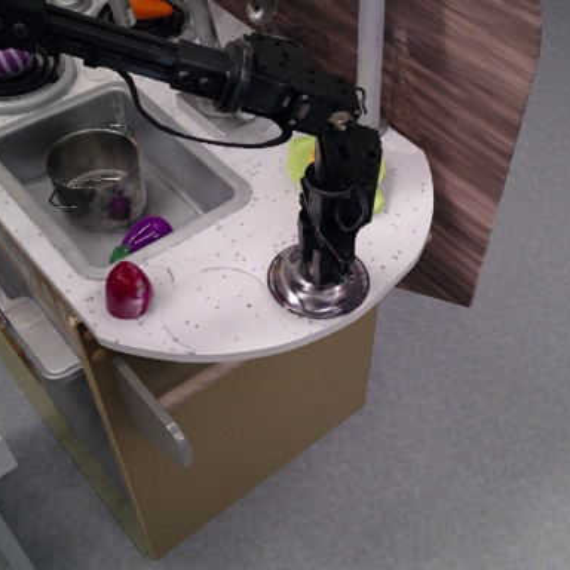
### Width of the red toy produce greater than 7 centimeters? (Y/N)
N.

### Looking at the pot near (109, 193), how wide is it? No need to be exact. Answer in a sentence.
The pot near (109, 193) measures 9 centimeters across.

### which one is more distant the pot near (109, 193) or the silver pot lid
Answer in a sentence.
As for the pot near (109, 193) and the silver pot lid, the farther away is the pot.

